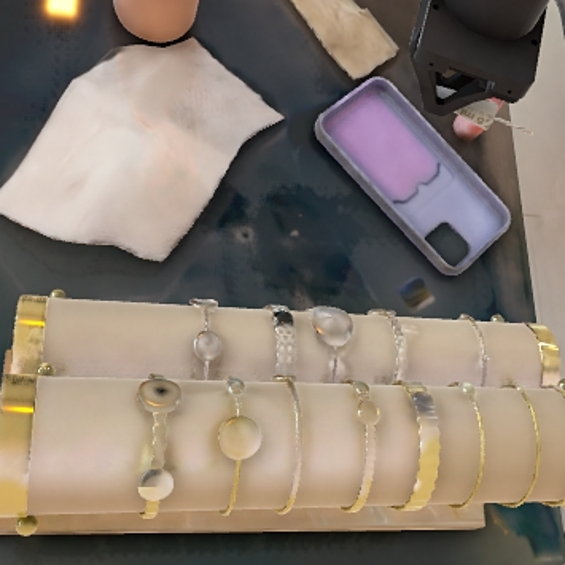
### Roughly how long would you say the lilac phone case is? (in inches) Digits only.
6.1

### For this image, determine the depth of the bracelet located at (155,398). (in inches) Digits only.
13.0

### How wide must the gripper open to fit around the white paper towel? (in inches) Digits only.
4.7

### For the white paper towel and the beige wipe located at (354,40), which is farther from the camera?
beige wipe

